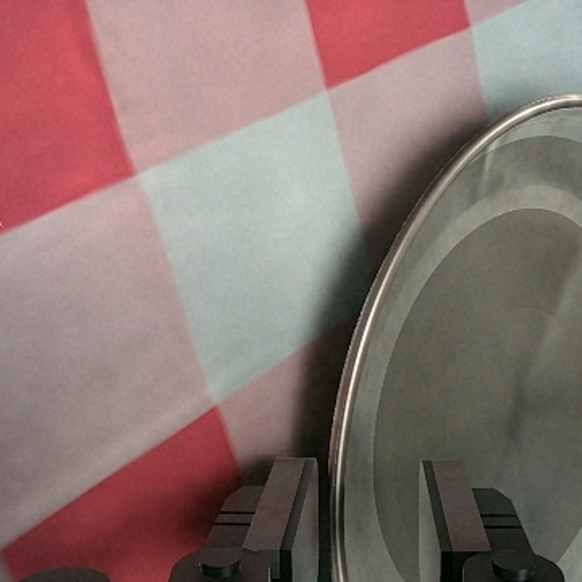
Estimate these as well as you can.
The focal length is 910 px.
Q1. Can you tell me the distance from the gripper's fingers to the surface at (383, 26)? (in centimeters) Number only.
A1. 8.9

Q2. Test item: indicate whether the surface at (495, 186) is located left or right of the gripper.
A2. right

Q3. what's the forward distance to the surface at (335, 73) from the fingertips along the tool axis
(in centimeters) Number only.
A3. 2.3

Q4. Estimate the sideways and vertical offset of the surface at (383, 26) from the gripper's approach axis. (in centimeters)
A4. 0.2 right / 8.3 up

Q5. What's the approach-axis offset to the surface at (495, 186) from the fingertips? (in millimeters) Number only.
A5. 51

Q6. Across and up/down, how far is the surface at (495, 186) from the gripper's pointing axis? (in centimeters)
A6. 2.6 right / 5.3 up

